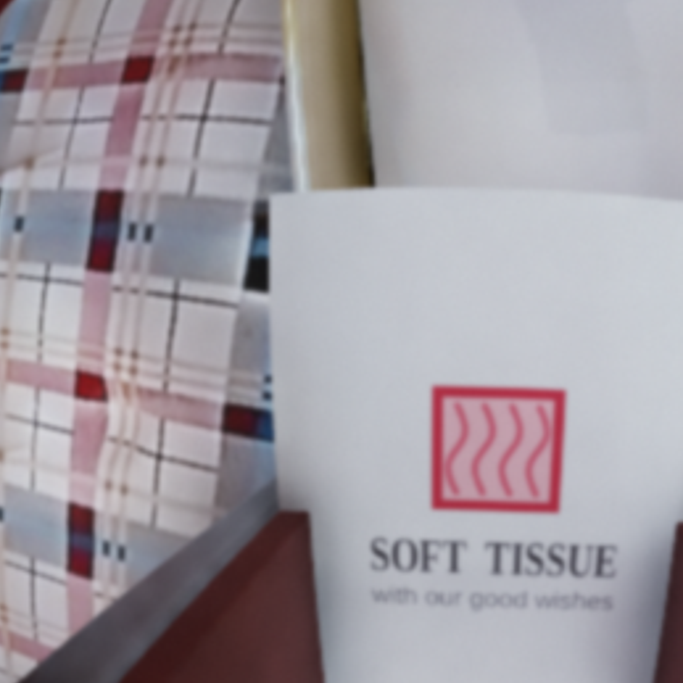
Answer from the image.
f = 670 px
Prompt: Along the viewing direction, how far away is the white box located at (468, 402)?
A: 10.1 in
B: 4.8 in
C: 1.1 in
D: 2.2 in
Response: D

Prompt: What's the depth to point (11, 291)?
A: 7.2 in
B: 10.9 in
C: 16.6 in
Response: A

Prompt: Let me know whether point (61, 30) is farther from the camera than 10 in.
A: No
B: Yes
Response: A

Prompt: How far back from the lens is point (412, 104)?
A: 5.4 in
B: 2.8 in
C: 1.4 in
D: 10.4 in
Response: A

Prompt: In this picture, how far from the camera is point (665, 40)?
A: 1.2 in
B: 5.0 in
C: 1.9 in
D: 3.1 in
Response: B

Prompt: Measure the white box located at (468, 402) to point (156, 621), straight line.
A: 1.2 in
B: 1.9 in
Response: A

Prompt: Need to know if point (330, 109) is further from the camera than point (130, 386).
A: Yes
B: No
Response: B

